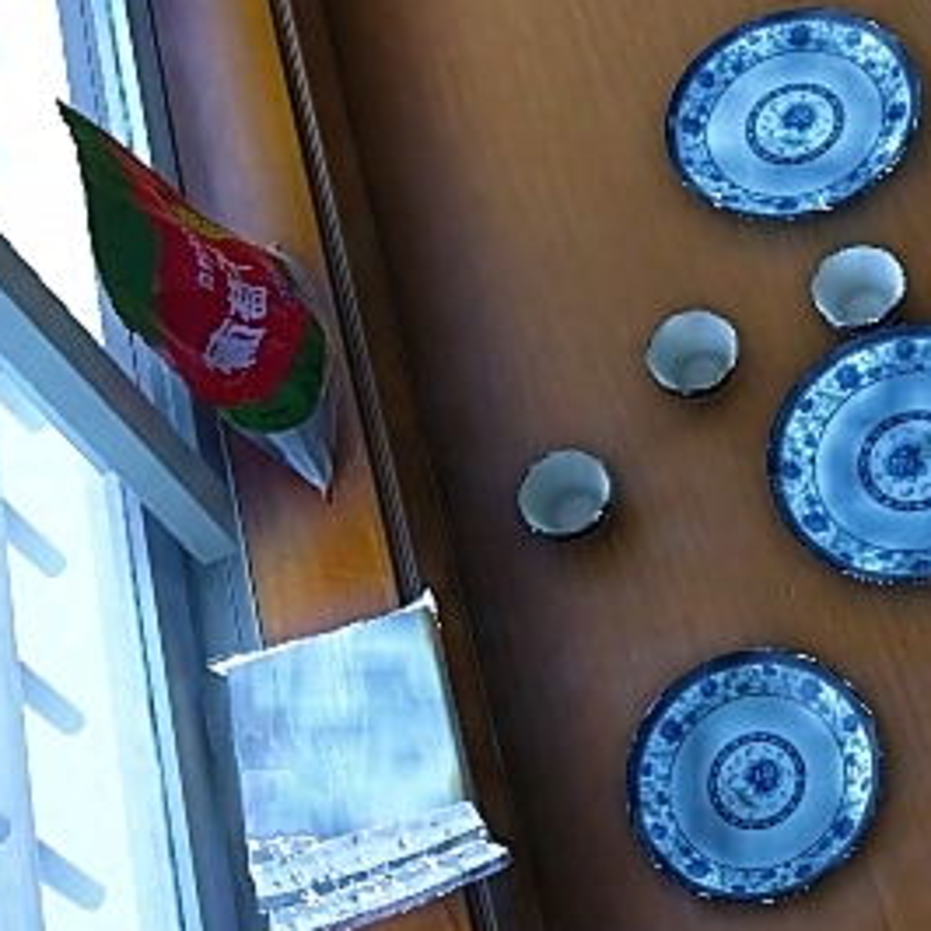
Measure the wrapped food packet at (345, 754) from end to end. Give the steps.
Physical span ≈ 14.5 cm
Opposite edges: (318, 637), (376, 881)
Apparent span = √((376 - 318)² + (881 - 637)²) = 251 px
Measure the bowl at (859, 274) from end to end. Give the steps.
Physical span ≈ 5.9 cm
Opposite edges: (812, 290), (905, 290)
Apparent span = 905 - 812 = 93 px
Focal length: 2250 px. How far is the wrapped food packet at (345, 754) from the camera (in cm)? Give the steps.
Distance = focal length · physical span / apparent span = 2250 · 14.5 / 251 = 130.0 cm
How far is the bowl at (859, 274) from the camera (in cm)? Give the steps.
Distance = focal length · physical span / apparent span = 2250 · 5.9 / 93 = 142.7 cm
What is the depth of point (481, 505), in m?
1.46
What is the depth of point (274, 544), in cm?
136.9
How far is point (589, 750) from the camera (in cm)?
134.3
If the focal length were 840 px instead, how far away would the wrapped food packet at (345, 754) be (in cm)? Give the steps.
Distance = focal length · physical span / apparent span = 840 · 14.5 / 251 = 48.5 cm
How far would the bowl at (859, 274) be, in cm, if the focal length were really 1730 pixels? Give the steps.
Distance = focal length · physical span / apparent span = 1730 · 5.9 / 93 = 109.8 cm
